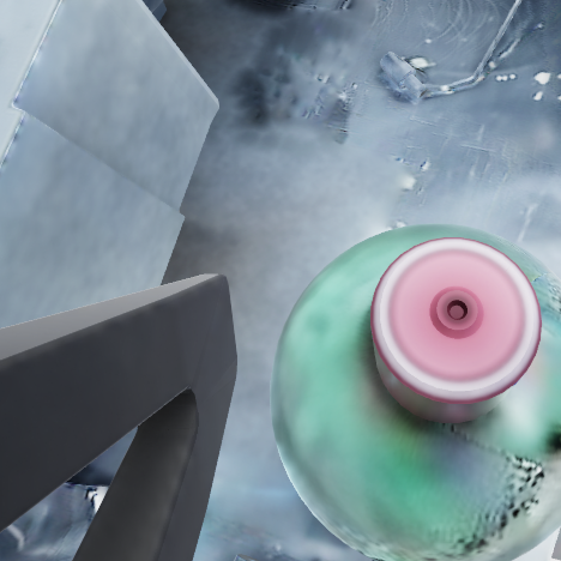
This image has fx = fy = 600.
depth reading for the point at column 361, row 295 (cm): 11.5
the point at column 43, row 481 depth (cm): 4.3
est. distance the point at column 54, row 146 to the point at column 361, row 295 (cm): 11.8
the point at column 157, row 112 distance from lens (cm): 24.2
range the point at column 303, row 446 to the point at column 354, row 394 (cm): 1.6
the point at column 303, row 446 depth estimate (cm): 11.8
